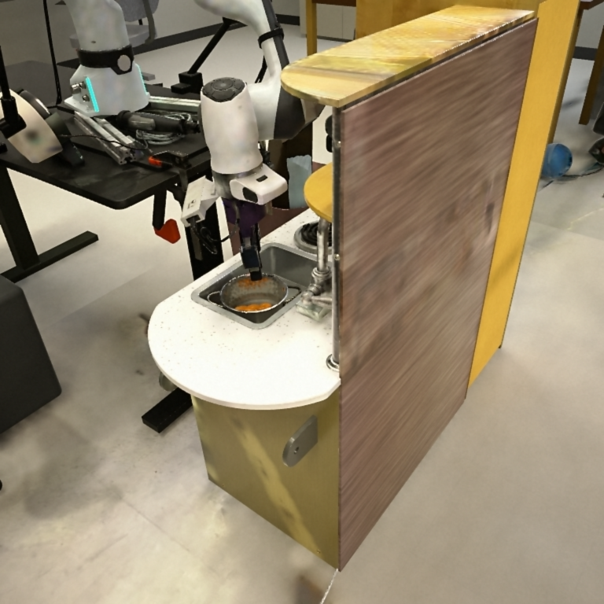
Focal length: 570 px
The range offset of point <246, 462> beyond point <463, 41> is 0.386 m.
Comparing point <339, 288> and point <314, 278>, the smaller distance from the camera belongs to point <339, 288>.
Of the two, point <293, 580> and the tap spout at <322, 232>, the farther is point <293, 580>.
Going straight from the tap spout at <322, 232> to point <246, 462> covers 0.570 m.
